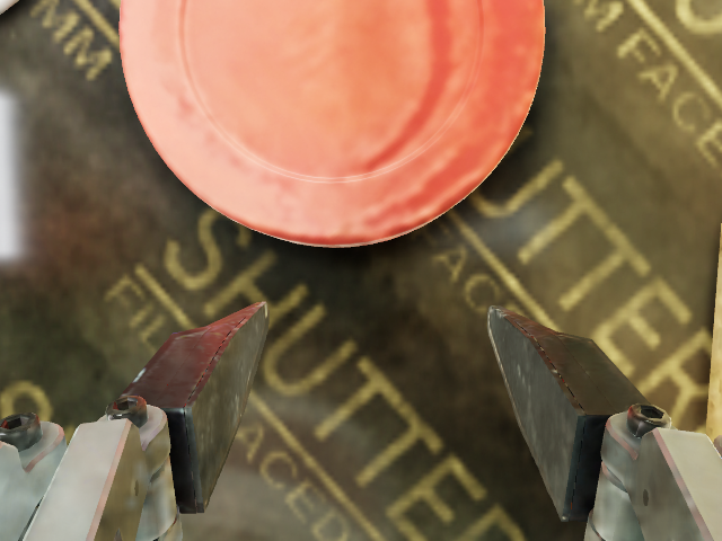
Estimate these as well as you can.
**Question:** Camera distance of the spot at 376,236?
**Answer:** 15.4 cm

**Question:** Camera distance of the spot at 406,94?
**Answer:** 15.3 cm

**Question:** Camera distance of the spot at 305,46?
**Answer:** 15.3 cm

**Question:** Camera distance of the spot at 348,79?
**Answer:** 15.3 cm

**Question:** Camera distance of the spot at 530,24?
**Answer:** 15.1 cm

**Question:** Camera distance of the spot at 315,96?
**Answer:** 15.4 cm

